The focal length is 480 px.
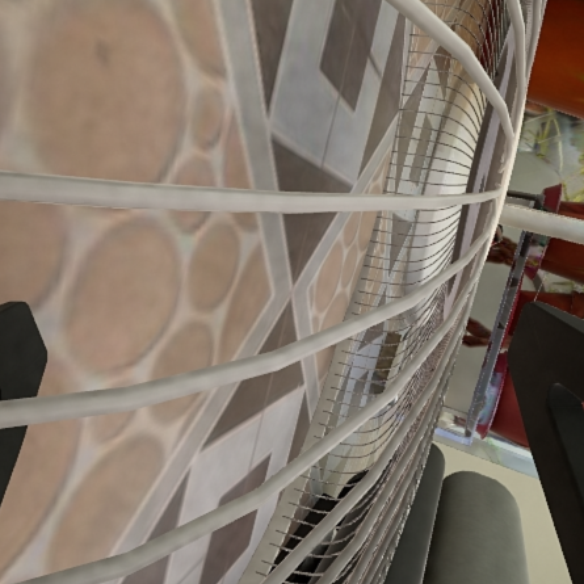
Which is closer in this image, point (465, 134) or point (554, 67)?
point (465, 134)

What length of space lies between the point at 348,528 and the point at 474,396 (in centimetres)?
92.0

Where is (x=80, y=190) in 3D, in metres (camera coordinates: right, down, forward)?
(-0.008, -0.004, 0.018)

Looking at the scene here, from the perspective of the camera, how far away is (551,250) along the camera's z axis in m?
0.969

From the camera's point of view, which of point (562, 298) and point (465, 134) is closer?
point (465, 134)

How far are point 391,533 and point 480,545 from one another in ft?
1.259

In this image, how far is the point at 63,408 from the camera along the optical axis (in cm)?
2.1

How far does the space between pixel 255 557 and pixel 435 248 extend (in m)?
0.463

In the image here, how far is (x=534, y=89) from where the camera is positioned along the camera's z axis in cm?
80.0

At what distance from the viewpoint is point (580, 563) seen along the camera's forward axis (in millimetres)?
72

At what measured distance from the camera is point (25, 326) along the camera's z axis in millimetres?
87

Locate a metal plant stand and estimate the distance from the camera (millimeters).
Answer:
(515, 282), 986 millimeters

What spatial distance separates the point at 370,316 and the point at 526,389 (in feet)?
0.212

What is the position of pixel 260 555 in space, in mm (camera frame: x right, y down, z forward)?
(-17, 145, 270)

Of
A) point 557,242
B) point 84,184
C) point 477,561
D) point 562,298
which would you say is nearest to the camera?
point 84,184

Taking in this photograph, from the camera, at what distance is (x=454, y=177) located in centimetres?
61.0

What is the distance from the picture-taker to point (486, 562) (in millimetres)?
369

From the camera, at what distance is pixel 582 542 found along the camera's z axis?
72 millimetres
